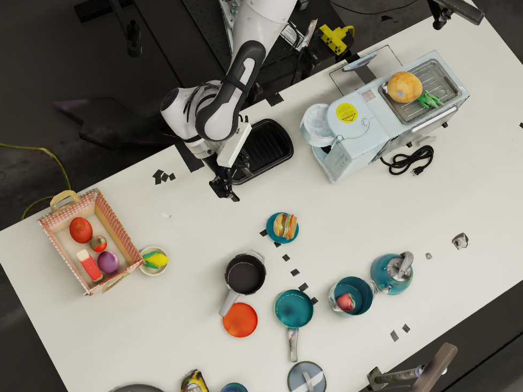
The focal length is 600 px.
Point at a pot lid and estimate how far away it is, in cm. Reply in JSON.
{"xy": [302, 384], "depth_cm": 167.9}
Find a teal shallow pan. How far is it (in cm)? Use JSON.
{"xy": [287, 308], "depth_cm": 174.8}
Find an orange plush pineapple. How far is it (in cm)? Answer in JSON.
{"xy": [403, 92], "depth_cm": 171.8}
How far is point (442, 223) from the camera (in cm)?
189.3
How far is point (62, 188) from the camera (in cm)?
257.5
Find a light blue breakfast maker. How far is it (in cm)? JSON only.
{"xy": [363, 127], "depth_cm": 172.4}
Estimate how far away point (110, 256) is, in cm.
166.9
